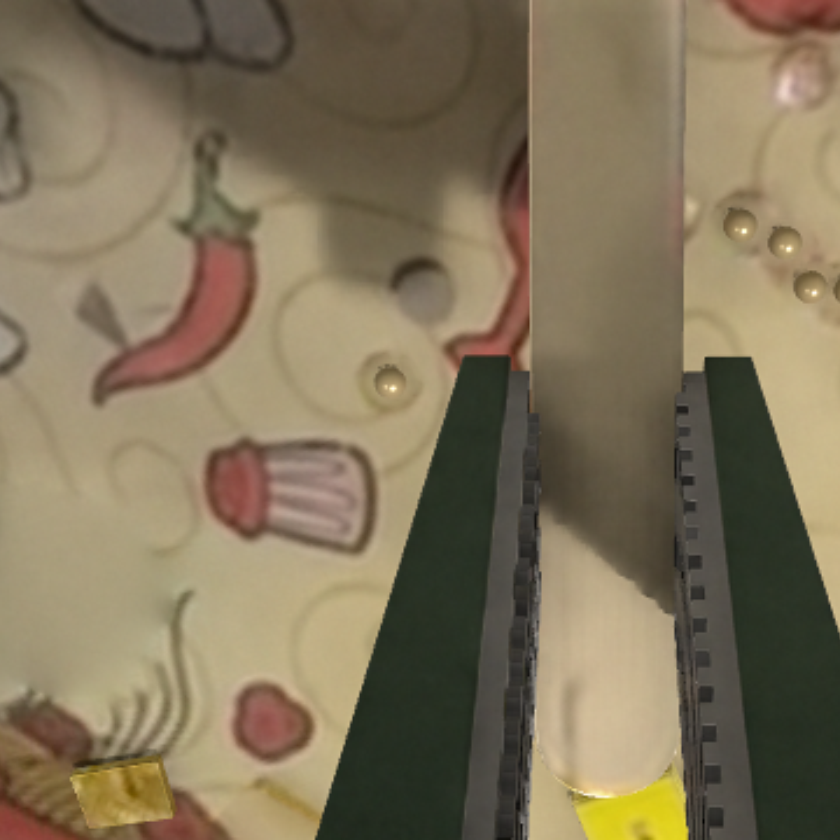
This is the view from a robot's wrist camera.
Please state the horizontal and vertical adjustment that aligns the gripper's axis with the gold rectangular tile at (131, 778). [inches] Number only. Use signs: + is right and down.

-2.8, 3.2

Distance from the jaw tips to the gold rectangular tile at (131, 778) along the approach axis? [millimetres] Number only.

46

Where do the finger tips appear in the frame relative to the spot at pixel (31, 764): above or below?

above

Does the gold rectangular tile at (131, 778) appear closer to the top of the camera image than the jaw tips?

no

